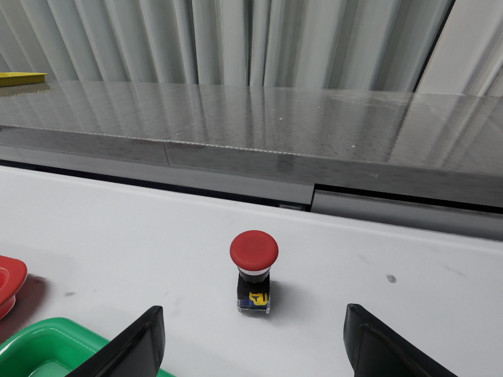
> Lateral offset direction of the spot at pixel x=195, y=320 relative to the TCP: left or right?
left
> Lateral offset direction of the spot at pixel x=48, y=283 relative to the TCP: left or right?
left
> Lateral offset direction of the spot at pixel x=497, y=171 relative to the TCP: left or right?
right
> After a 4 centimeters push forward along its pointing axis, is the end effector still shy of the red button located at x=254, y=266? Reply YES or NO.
YES
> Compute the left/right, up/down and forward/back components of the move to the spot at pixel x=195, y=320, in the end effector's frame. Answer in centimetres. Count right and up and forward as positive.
(-5.2, -7.7, 8.6)
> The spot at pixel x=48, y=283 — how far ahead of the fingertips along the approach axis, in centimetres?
11.8
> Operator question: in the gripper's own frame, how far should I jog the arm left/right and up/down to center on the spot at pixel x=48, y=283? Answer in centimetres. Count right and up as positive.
(-21.3, -6.2)
